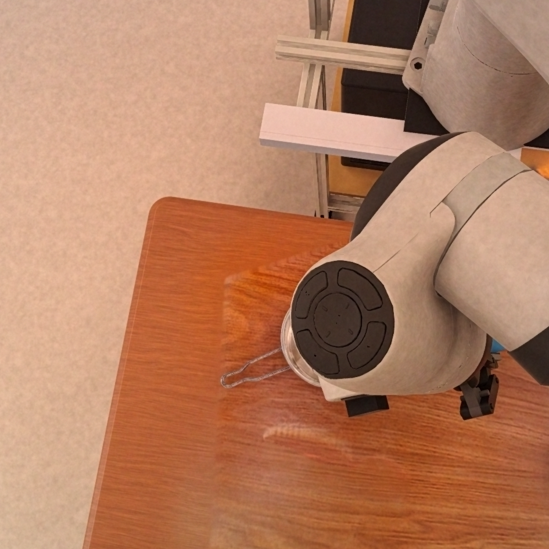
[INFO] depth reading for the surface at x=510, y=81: 0.83 meters
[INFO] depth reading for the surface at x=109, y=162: 1.66 meters
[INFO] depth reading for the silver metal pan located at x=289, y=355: 0.90 meters
